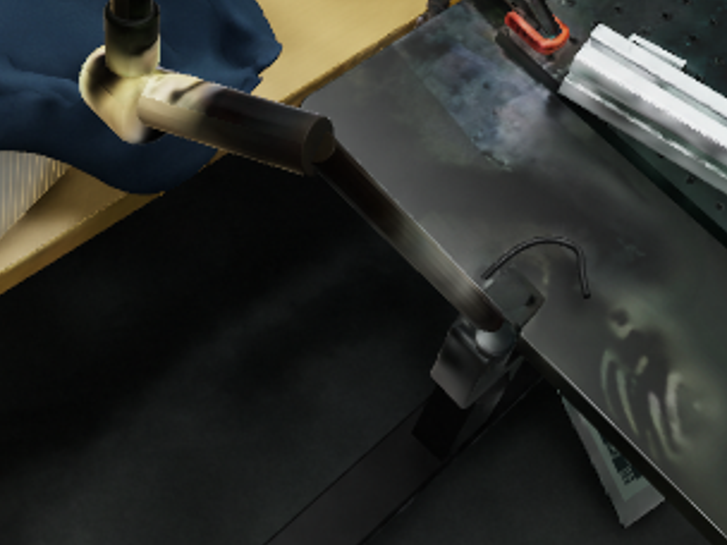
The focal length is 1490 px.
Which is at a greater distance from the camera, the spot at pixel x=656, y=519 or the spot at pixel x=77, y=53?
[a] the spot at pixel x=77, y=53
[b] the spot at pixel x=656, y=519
[b] the spot at pixel x=656, y=519
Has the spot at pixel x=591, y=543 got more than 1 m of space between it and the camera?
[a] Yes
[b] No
[a] Yes
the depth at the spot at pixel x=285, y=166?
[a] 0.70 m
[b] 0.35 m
[a] 0.70 m
